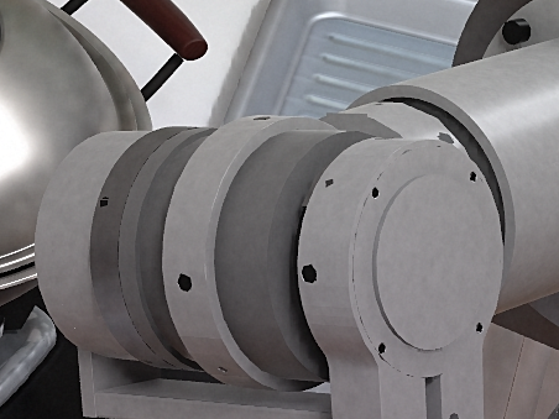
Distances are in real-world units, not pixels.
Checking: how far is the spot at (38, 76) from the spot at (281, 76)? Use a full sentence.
Going straight from the spot at (38, 76) to the spot at (281, 76) covers 0.48 m.

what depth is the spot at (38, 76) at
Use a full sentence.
The spot at (38, 76) lies at roughly 2.28 m from the camera.

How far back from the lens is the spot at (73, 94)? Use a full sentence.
The estimated depth of the spot at (73, 94) from the camera is 2.30 m.

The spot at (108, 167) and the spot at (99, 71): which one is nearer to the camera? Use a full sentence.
The nearer to the camera, of the spot at (108, 167) and the spot at (99, 71), is the spot at (108, 167).

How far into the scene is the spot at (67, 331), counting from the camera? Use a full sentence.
The z-distance from the camera to the spot at (67, 331) is 1.39 m.

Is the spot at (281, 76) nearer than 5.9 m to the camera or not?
yes

